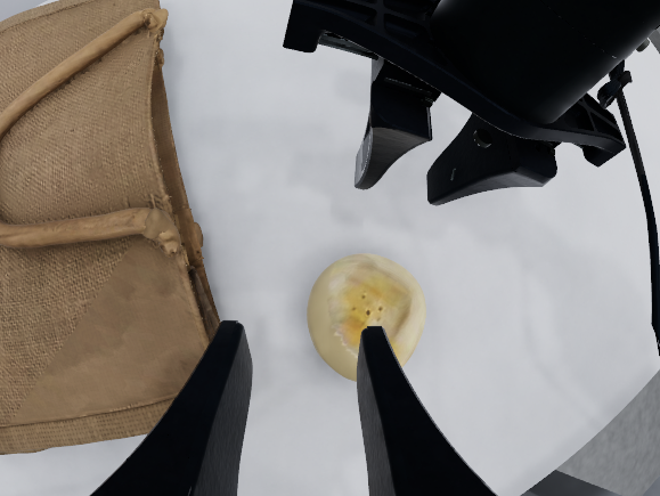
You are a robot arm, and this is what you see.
Q: distance from camera to the surface at x=494, y=15?
A: The camera sees the surface at x=494, y=15 at a depth of 76 millimetres.
Q: Quick one: the surface at x=627, y=79 or the surface at x=459, y=186, which is farther out from the camera?
A: In this photo, of the surface at x=459, y=186 and the surface at x=627, y=79, the more distant one is the surface at x=459, y=186.
Q: Which is the closer of the two, the surface at x=388, y=125 or the surface at x=149, y=310?
A: Depth-wise, of the surface at x=388, y=125 and the surface at x=149, y=310, the nearer is the surface at x=388, y=125.
Q: Give me the depth of the surface at x=19, y=128.
A: From where the picture was taken, the surface at x=19, y=128 is about 182 millimetres away.
Q: How far away does the surface at x=115, y=419 sit from the point where this was shot?
A: Seen from the camera, the surface at x=115, y=419 lies at a depth of 159 millimetres.
Q: How long would a straight line from the surface at x=115, y=419 to the surface at x=459, y=186 be?
A: The Euclidean distance from the surface at x=115, y=419 to the surface at x=459, y=186 measures 214 millimetres.
